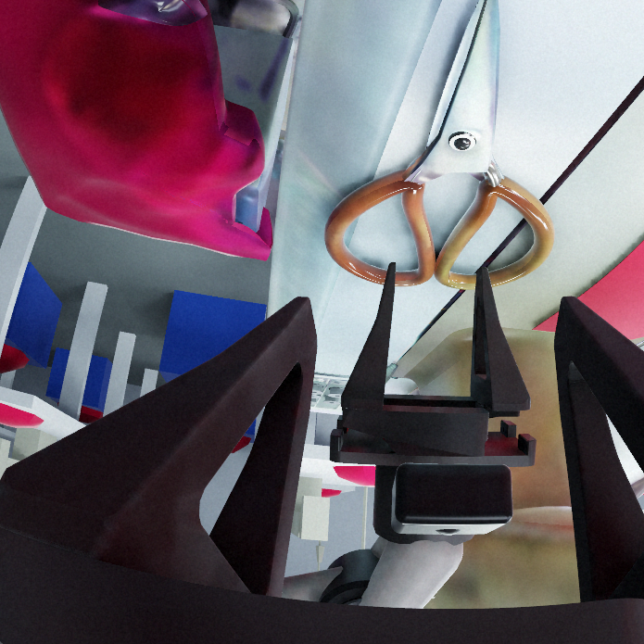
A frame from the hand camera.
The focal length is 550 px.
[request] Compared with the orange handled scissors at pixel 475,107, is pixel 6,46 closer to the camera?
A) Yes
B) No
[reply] B
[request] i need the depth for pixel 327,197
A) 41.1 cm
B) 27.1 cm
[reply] B
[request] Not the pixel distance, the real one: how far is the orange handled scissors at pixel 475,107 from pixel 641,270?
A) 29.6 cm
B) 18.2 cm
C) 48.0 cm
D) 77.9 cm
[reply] B
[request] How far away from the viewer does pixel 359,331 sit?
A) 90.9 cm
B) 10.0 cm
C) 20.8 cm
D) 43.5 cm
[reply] D
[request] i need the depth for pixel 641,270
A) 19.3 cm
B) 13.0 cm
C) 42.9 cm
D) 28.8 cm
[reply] D
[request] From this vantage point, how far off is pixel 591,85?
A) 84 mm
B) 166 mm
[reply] B
